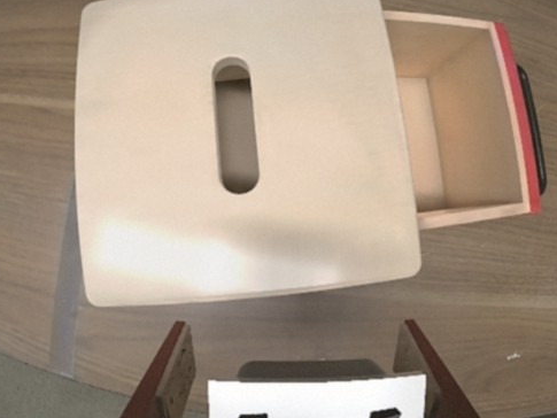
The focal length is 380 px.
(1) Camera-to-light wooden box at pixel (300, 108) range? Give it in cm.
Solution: The camera is separated from the light wooden box at pixel (300, 108) by 15.9 centimeters.
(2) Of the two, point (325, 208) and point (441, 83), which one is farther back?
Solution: Of point (325, 208) and point (441, 83), the one with the larger depth is point (441, 83).
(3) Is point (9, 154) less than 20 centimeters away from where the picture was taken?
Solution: nope
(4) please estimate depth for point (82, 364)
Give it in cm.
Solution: The distance from the camera to point (82, 364) is 26.0 centimeters.
